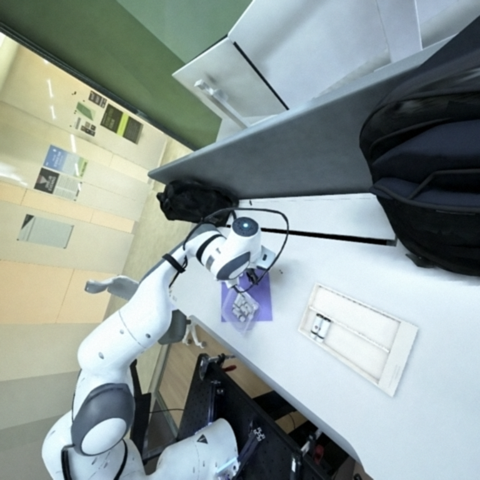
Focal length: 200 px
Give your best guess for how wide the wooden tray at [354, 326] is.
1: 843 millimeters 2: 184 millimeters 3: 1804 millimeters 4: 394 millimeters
2
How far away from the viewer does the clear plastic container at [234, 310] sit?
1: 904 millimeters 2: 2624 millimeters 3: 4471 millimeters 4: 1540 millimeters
1
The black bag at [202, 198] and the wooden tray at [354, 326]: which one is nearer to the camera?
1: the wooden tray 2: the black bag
1
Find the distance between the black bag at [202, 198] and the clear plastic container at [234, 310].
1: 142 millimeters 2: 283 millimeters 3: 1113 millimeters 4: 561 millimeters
4
